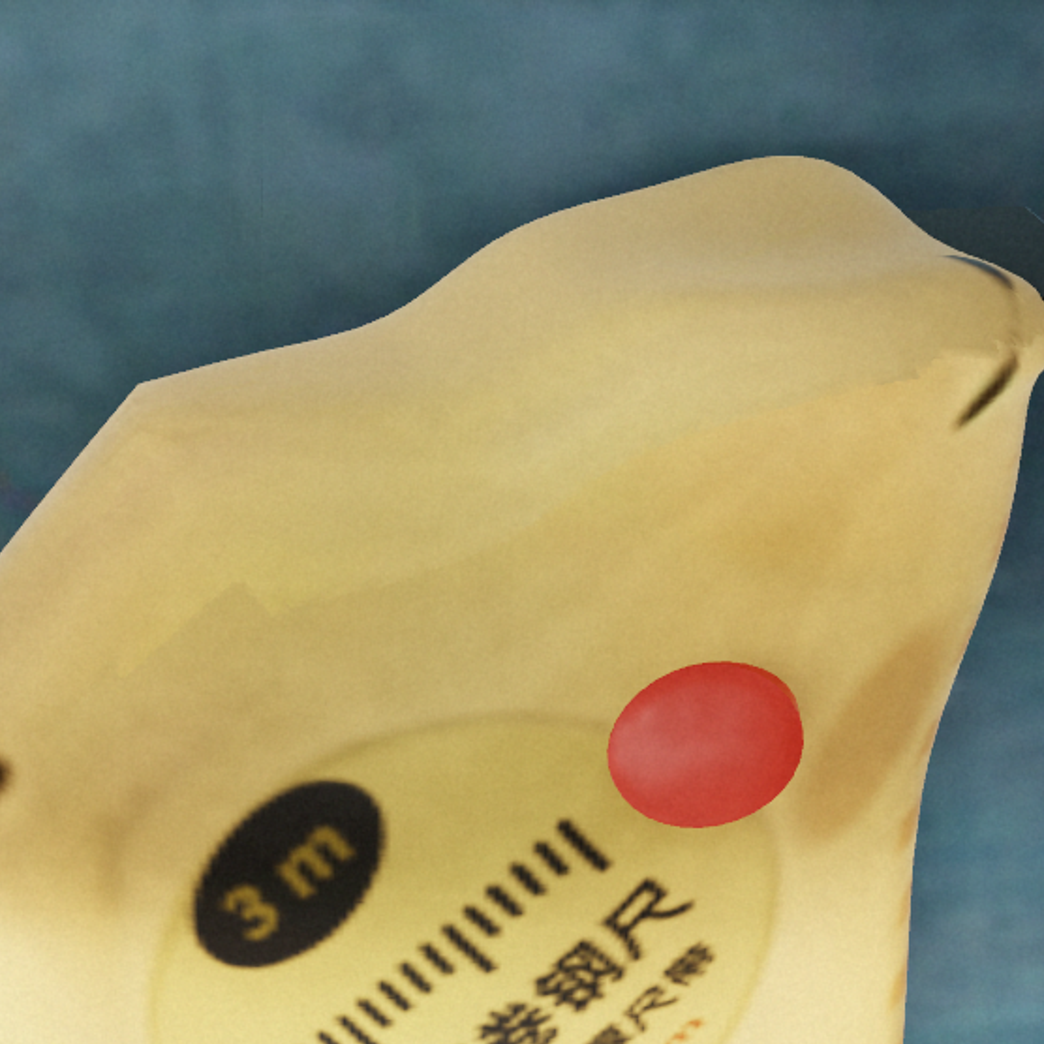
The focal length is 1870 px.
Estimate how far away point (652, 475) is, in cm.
9.8
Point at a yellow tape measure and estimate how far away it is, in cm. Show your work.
Pixel: (400, 915)
Edges: (15, 535), (919, 805)
Span in the image = √((919 - 15)² + (805 - 535)²) = 943 px
Real span ≈ 5.7 cm
Distance from the camera = focal length × real span / span in the image = 1870 × 5.7 / 943 = 11.3 cm
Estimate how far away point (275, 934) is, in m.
0.109
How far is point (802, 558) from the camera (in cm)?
10.0
